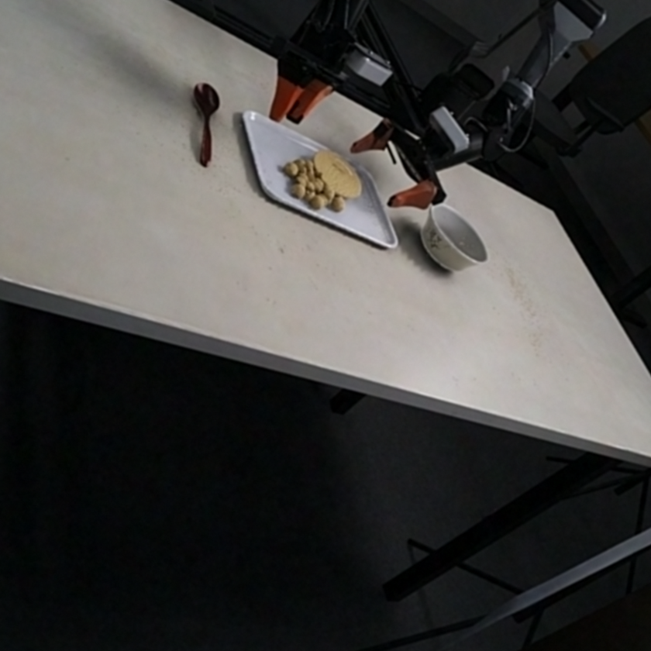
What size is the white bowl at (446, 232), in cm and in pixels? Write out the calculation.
Real span ≈ 10.8 cm
Edge pixels: (427, 217), (475, 266)
Apparent span = √((475 - 427)² + (266 - 217)²) = 69 px
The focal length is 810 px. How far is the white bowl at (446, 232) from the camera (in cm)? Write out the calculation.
Distance = focal length × real span / apparent span = 810 × 10.8 / 69 = 126.8 cm
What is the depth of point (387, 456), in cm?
218.8
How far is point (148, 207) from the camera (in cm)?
89.6
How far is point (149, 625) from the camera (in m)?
1.433
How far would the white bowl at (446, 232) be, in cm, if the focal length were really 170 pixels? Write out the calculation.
Distance = focal length × real span / apparent span = 170 × 10.8 / 69 = 26.6 cm
